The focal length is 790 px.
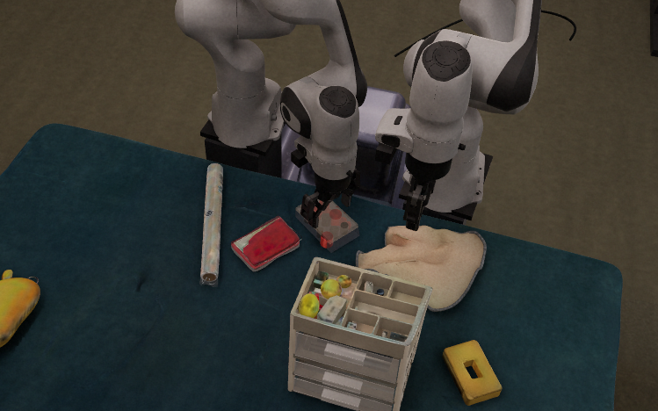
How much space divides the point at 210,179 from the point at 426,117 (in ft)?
2.37

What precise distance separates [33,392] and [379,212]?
79.5 centimetres

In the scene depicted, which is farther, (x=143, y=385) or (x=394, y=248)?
(x=394, y=248)

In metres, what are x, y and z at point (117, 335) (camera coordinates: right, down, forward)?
(-0.410, 0.253, 1.522)

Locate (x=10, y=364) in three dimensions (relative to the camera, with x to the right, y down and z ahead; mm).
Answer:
(-598, 297, 1474)

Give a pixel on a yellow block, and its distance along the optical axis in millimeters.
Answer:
(460,377), 1469 millimeters

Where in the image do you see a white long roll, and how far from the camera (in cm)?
[217,172], 176.2 cm

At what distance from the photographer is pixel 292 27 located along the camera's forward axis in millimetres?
1643

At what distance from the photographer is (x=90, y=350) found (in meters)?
1.50

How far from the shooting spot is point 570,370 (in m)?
1.52

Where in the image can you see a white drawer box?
[324,348]

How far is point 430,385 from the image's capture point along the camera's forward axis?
1483 millimetres

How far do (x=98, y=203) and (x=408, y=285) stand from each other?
0.77 meters

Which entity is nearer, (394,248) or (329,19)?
(329,19)

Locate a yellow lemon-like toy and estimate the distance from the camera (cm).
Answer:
(309,310), 127.9 cm

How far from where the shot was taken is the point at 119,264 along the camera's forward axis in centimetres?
163.1

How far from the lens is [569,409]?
1.46 m

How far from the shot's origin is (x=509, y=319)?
158.7 cm

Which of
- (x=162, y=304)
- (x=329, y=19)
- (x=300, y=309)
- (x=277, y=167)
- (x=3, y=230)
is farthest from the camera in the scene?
(x=277, y=167)

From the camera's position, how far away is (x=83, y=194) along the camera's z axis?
1.75 metres

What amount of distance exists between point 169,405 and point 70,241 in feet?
1.48
